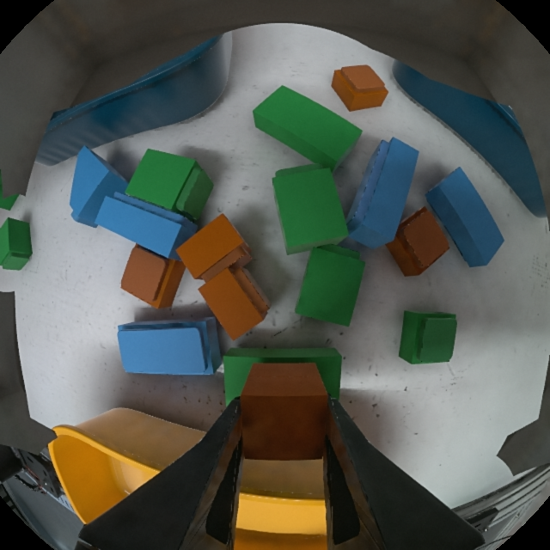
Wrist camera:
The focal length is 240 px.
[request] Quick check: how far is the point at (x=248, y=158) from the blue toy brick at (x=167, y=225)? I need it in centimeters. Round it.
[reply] 7
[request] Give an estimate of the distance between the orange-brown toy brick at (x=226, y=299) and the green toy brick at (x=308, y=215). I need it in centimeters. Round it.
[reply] 6
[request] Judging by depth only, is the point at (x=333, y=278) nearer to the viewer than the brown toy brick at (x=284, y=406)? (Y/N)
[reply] N.
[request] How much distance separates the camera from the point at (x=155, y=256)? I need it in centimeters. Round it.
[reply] 13
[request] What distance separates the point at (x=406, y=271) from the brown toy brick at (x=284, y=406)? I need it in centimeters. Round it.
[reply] 11
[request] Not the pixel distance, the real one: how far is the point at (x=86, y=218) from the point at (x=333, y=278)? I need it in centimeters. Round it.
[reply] 17
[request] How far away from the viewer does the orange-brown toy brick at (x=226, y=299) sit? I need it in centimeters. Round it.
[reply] 12
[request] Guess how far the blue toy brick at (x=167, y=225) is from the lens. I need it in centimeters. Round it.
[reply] 12
